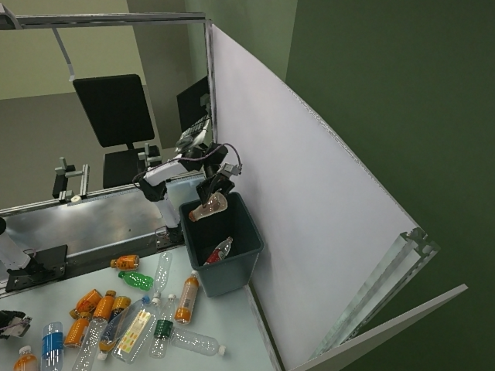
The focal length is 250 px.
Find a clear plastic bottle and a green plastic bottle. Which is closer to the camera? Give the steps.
Clear plastic bottle: pixel (219, 202), depth ≈ 83.3 cm
Green plastic bottle: pixel (147, 283), depth ≈ 109.4 cm
Comparison: 83.3 < 109.4
Closer: clear plastic bottle
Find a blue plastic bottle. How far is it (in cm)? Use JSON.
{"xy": [53, 357], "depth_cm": 88.6}
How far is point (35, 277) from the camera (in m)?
1.08
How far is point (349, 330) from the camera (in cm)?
41.8
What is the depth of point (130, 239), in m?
1.31
